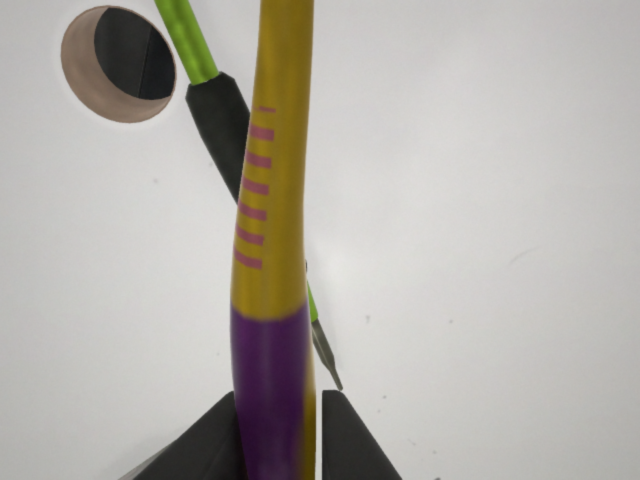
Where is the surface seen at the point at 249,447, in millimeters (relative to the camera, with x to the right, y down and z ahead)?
(-10, 28, 74)

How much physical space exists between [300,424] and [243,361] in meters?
0.01

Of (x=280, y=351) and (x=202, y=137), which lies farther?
(x=202, y=137)

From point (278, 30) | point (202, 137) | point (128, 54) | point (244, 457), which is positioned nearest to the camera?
point (278, 30)

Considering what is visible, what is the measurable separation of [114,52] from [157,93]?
0.372 feet

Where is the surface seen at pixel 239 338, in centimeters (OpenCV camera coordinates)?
(-1.0, 1.2, 6.6)

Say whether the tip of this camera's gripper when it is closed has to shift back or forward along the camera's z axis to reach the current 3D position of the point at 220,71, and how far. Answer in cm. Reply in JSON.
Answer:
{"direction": "forward", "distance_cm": 2.0}

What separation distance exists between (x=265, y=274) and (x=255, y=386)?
0.051 feet

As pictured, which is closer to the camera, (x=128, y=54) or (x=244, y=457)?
(x=244, y=457)

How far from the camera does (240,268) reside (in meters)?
0.06

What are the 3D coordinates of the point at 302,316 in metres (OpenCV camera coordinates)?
(-0.002, 0.009, 0.066)

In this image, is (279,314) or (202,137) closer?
(279,314)

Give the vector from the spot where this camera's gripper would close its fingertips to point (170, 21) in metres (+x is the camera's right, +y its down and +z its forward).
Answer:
(-0.021, -0.069, 0.011)

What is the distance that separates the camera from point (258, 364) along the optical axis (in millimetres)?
66

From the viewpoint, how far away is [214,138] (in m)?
0.11

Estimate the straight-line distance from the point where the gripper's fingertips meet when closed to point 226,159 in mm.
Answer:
52

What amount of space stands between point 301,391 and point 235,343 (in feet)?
0.04

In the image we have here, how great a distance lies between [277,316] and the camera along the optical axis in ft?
0.21

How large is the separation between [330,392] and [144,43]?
59.4 centimetres

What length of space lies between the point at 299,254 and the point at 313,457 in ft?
0.11

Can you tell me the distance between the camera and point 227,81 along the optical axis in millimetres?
105

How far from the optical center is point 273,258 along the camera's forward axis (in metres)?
0.06

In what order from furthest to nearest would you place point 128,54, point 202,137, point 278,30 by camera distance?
point 128,54 → point 202,137 → point 278,30

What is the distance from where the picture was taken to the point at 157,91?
2.316 feet

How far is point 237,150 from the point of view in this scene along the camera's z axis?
0.11 m

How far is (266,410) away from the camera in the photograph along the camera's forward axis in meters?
0.07
